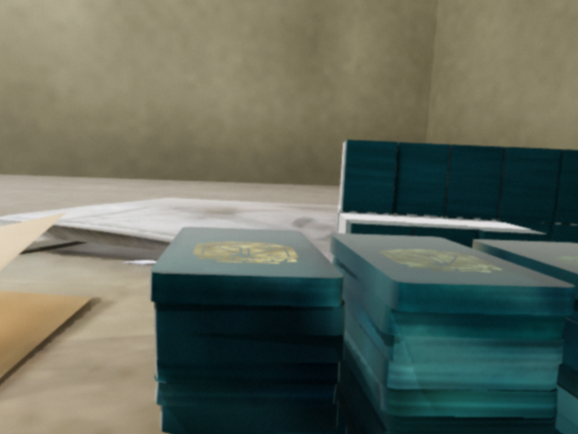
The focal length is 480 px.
From the camera, how far is the dark teal block at (424,176), in cm?
Answer:
Approximately 44.0 cm
From the camera, how far is the point at (415,245), in cm?
Answer:
Approximately 18.7 cm
From the camera, how far is the point at (346,250), in cm?
Answer:
Approximately 17.8 cm
From the camera, how far is the point at (17,335), in cm?
Answer:
Approximately 26.6 cm
From the camera, how far is the point at (534,367), in cm?
Answer:
Approximately 13.5 cm
